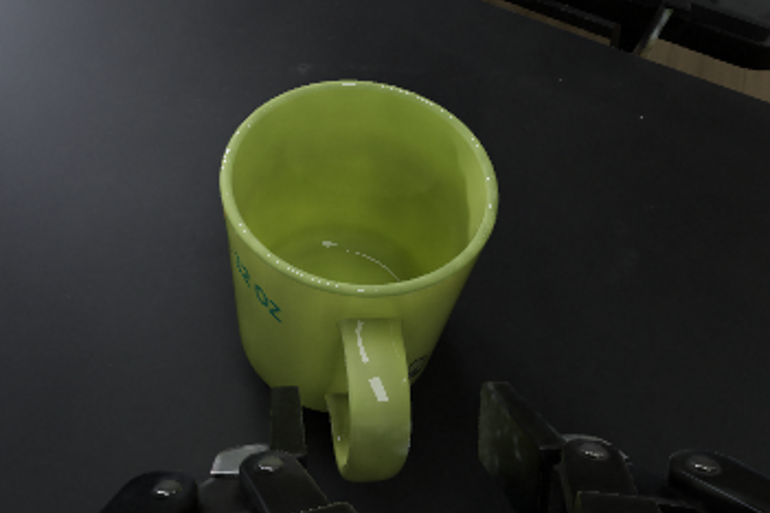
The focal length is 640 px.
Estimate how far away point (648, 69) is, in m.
0.384
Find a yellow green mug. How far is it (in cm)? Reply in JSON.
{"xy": [306, 226], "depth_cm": 28.0}
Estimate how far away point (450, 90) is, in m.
0.363
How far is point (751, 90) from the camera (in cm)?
155.8
